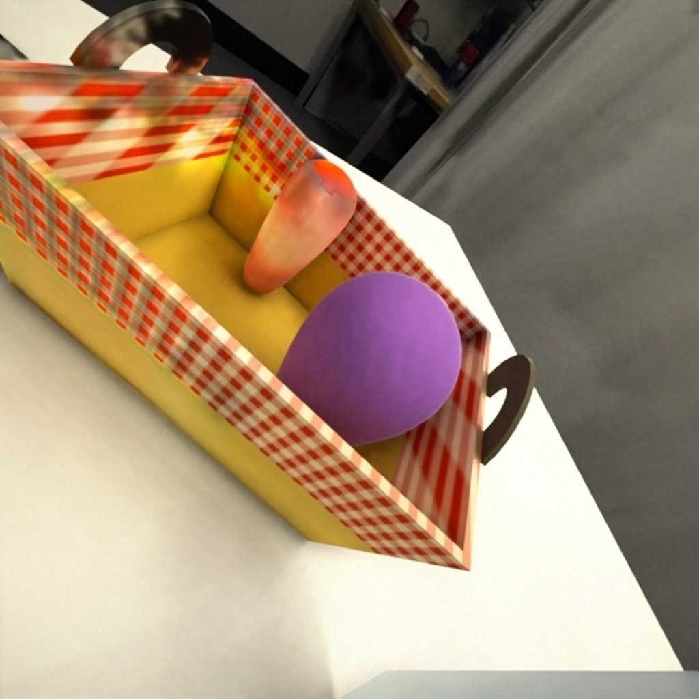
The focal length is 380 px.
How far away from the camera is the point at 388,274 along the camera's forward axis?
0.181 m

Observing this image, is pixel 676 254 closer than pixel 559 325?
Yes

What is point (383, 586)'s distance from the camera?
235mm

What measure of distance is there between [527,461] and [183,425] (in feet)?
1.271

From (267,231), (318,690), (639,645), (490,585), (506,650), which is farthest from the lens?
(639,645)

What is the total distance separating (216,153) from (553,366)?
101.2 cm

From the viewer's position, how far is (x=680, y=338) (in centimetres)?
83.7

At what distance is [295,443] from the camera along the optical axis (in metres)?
0.150

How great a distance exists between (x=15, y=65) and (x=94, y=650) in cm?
21.8

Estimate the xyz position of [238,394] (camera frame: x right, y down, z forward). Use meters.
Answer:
(-0.043, 0.018, 0.148)

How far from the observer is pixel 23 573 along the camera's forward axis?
0.142 meters

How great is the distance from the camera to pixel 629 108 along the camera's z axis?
0.970 metres

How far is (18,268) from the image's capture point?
0.174m

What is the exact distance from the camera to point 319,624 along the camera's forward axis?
0.199 m

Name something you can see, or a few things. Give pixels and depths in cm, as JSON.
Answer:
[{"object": "purple toy fruit", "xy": [366, 325], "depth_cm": 16.1}, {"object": "reddish toy food", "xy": [326, 201], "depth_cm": 22.3}]

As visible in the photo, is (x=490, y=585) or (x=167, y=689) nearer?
(x=167, y=689)

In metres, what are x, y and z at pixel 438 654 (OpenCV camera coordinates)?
(0.055, 0.189, 0.234)

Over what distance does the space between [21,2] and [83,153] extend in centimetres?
26.8
